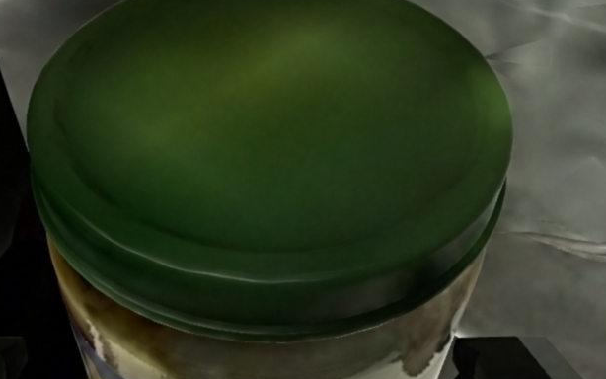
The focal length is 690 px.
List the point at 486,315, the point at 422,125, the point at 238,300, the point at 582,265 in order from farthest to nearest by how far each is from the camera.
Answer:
the point at 486,315 > the point at 582,265 > the point at 422,125 > the point at 238,300

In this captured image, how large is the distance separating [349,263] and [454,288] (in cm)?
2.9

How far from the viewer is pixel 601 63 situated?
141 millimetres

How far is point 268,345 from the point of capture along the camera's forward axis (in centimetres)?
9.7

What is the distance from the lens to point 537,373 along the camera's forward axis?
0.363 feet

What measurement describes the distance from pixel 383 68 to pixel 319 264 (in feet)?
0.142

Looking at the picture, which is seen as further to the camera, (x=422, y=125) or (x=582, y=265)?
(x=582, y=265)

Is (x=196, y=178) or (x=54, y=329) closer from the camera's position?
(x=196, y=178)

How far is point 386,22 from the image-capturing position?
12.5cm

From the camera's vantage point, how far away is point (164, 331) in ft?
0.322

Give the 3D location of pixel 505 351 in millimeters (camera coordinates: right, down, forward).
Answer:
(33, 26, 117)

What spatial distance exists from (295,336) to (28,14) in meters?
0.307

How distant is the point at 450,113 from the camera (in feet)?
0.355

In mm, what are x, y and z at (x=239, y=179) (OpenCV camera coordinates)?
(-9, -1, 96)

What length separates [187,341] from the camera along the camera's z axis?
0.098 m

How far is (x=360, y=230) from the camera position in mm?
91

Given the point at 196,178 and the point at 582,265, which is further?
the point at 582,265

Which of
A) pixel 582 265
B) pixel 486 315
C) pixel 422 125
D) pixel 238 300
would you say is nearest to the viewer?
pixel 238 300

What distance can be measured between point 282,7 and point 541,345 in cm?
7.4

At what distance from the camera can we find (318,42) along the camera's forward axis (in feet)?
0.392

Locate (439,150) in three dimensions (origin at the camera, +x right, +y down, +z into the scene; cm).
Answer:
(2.0, -0.6, 10.2)

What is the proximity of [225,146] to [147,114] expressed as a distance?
0.55 inches

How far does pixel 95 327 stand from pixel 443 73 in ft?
0.226
